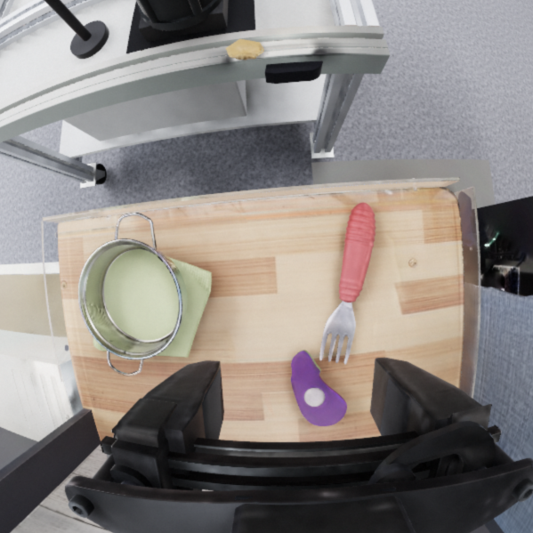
Q1. Which way should you move, and how far in each direction, so you point directly at the purple toy eggplant in m?
A1. right: 0.024, then down: 0.084

Q2. Which way should you move, and how far in each direction, so you point directly at the surface at x=346, y=232 in m?
A2. right: 0.045, then up: 0.060

Q3. Which way should you move, and how far in each direction, so you point directly at the fork in m?
A3. right: 0.050, then up: 0.046

